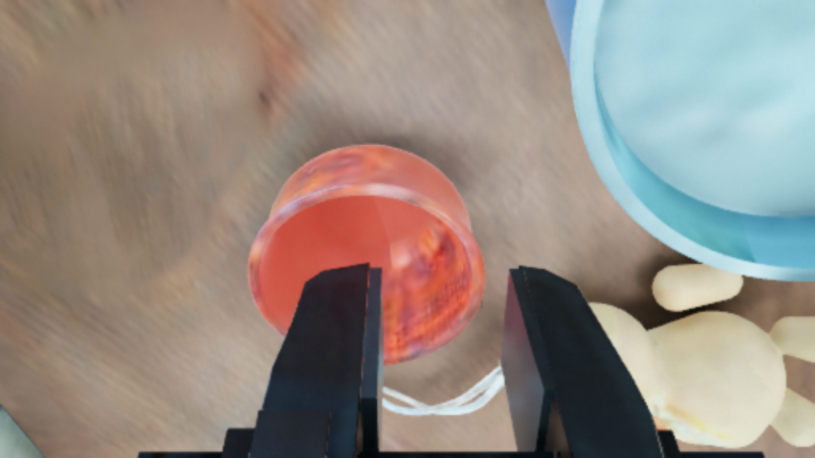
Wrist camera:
fingertips—the point at (483, 434) distance (meters)? Answer: 0.090 meters.
To grab the point at (32, 372), do I steer left or right? Answer: Left.
How long is a straight line from the fingertips to the point at (182, 194) (meters)? Answer: 0.069 meters.
